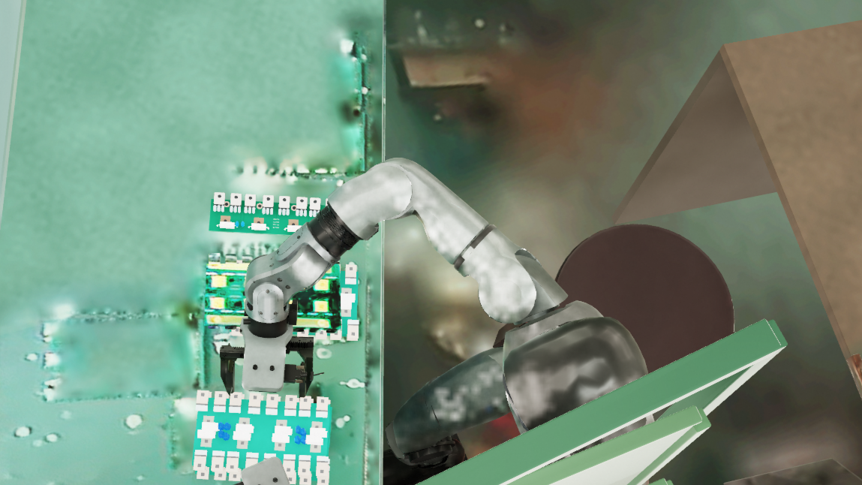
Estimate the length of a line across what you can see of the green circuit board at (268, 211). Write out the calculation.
Real size ≈ 5.4 cm
Opposite edges: (267, 234), (269, 195)
Size in pixels = sqrt((269 - 267)^2 + (234 - 195)^2) = 39 px
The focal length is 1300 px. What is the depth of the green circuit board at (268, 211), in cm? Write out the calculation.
Depth = focal length * real size / size in pixels = 1300 * 5.4 / 39 = 180.0 cm
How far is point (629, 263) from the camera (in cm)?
222.8
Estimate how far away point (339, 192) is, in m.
1.51
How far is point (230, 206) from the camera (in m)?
1.77
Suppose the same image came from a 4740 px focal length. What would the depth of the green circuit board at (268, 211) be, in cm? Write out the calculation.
Depth = focal length * real size / size in pixels = 4740 * 5.4 / 39 = 656.3 cm
